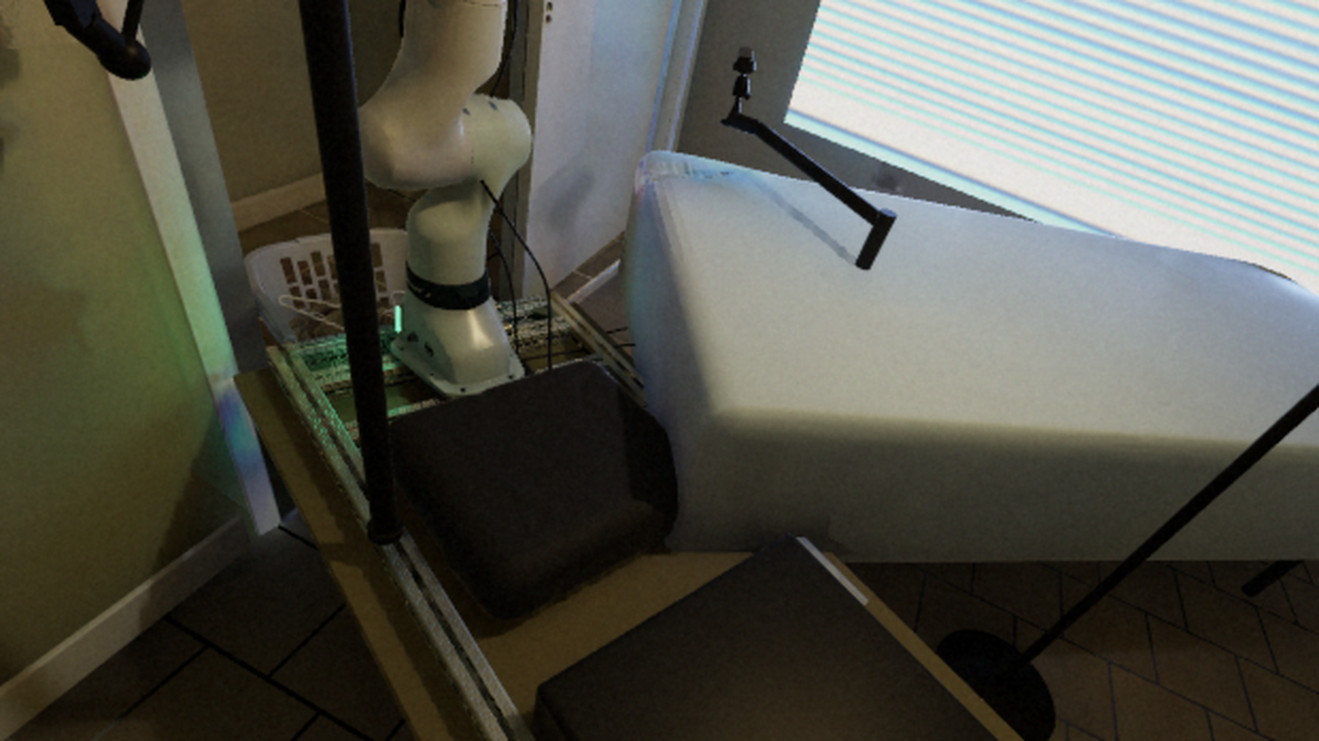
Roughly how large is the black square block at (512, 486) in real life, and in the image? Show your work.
Real size ≈ 34.6 cm
Opposite edges: (429, 533), (648, 411)
Size in pixels = √((648 − 429)² + (533 − 411)²) = 251 px
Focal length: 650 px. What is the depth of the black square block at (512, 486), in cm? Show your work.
Depth = focal length × real size / size in pixels = 650 × 34.6 / 251 = 89.6 cm
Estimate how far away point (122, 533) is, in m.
0.95
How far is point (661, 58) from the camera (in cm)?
206.4
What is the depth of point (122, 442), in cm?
88.8
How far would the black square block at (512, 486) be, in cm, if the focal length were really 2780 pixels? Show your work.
Depth = focal length × real size / size in pixels = 2780 × 34.6 / 251 = 383.2 cm
